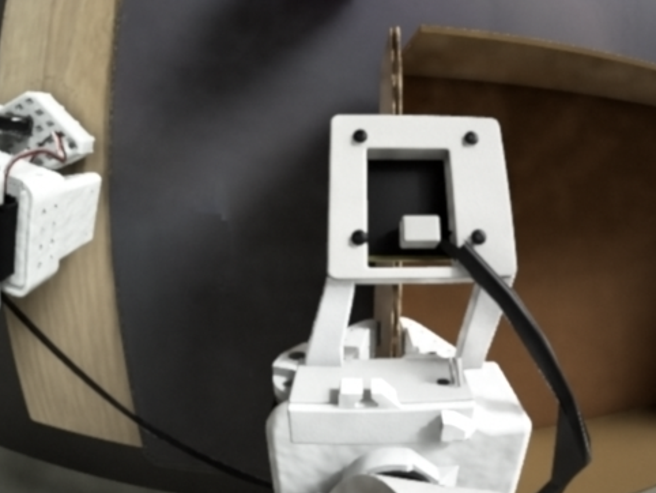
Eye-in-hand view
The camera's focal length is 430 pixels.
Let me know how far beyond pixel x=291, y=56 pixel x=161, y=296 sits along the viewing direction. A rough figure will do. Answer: about 4 centimetres
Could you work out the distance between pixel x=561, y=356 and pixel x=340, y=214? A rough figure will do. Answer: about 23 centimetres
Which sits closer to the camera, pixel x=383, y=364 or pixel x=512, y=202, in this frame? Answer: pixel x=383, y=364
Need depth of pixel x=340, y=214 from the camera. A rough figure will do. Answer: about 10 centimetres
